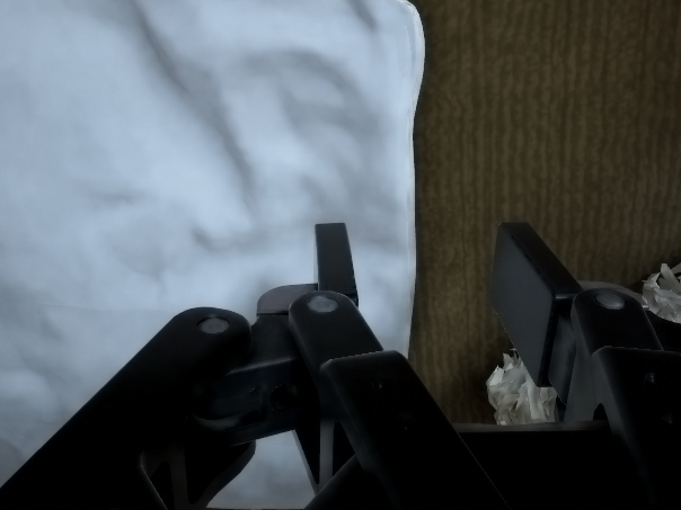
**Question:** How far into the scene is the surface at <581, 159>, counting from the camera?
**Answer:** About 20.5 cm.

**Question:** How far into the scene is the surface at <431, 101>, counting from the camera?
**Answer:** About 19.4 cm.

**Question:** How far into the scene is the surface at <327, 306>, counting from the camera?
**Answer:** About 12.4 cm.

